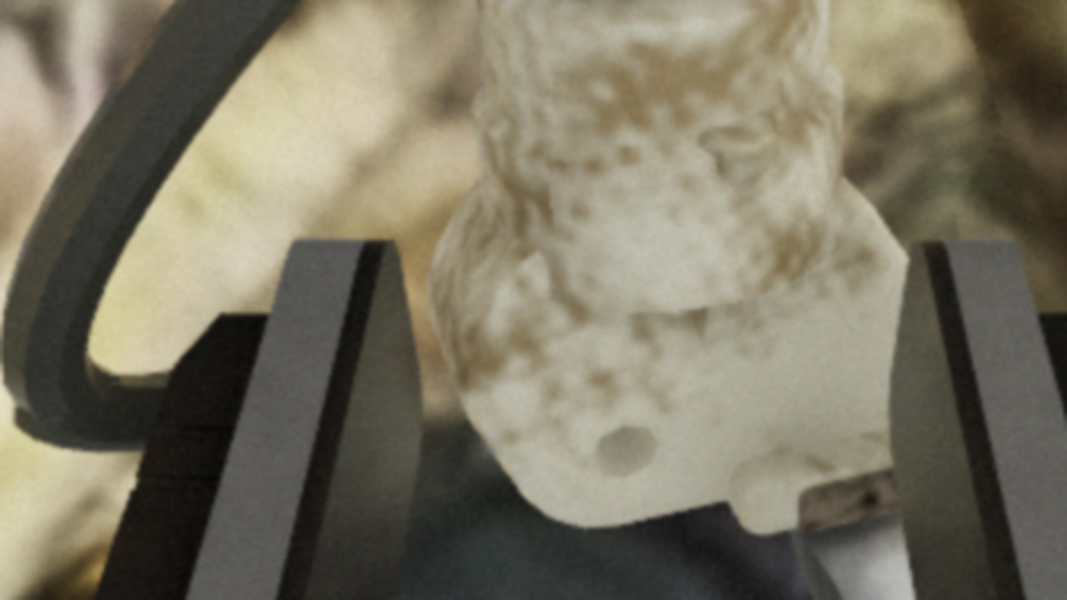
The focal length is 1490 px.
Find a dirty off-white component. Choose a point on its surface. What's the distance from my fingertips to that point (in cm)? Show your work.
Where the fingertips would meet: pixel (654, 377), depth ≈ 10.9 cm
Dirty off-white component: pixel (737, 361), depth ≈ 13.1 cm
Forward = object depth − fingertip depth = 13.1 − 10.9 = 2.2 cm
Right of the fingertips ≈ 0.7 cm
Down from the fingertips ≈ 0.0 cm
Straight-line distance = √(forward² + right² + down²) = √(2.2² + 0.7² + 0.0²) = 2.3 cm
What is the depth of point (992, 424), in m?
0.092
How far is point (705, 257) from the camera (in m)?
0.118
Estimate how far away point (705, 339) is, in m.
0.128
